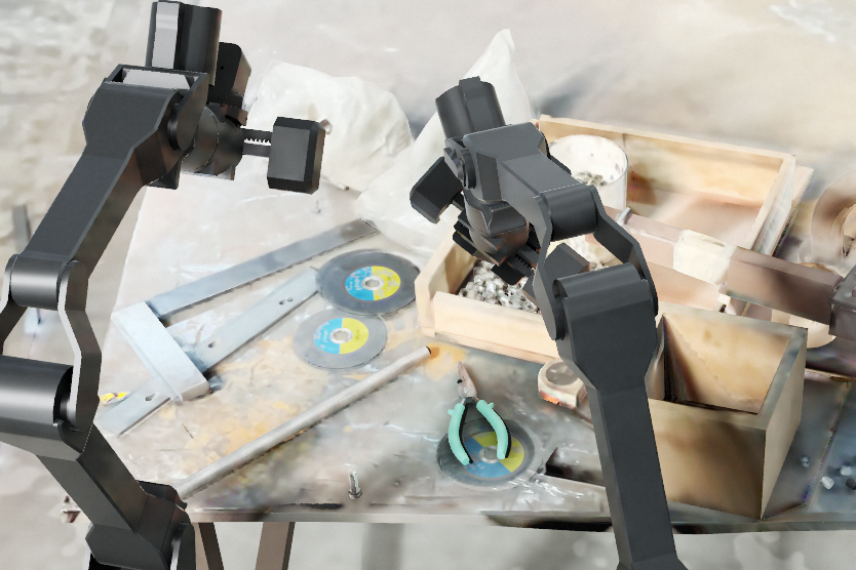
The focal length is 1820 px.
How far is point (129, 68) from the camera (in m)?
1.448
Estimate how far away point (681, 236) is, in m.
1.711
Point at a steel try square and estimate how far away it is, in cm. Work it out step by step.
Pixel: (272, 266)
Edge pixels: (154, 308), (368, 224)
Size in pixels = sqrt((368 - 154)^2 + (308 - 224)^2) = 230 px
Physical size ≈ 26.0 cm
Distance = focal length * physical size / size in pixels = 1820 * 26.0 / 230 = 205.7 cm
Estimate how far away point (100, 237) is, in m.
1.333
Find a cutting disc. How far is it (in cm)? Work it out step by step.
Pixel: (349, 353)
Edge pixels: (295, 329), (383, 348)
Size in pixels = sqrt((383 - 295)^2 + (348 - 329)^2) = 90 px
Physical size ≈ 9.9 cm
Distance = focal length * physical size / size in pixels = 1820 * 9.9 / 90 = 200.2 cm
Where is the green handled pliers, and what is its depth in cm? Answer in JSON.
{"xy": [454, 436], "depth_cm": 176.6}
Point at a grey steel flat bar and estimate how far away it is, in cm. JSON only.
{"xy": [277, 307], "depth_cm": 193.3}
